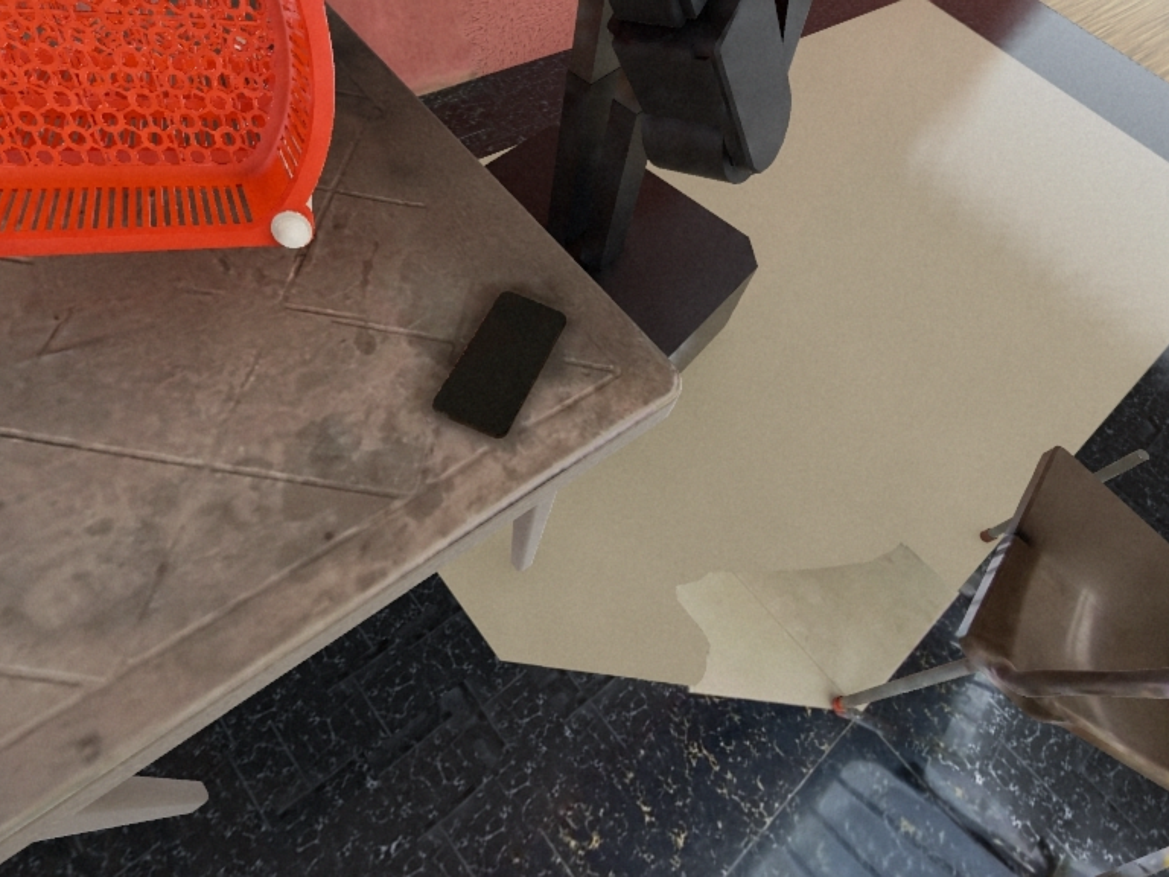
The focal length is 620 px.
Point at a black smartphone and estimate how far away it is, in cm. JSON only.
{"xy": [535, 329], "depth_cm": 63.0}
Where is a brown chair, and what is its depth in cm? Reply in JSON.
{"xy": [1102, 621], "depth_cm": 86.2}
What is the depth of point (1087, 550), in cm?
91.5
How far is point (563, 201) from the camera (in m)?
1.212
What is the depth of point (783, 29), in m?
0.542
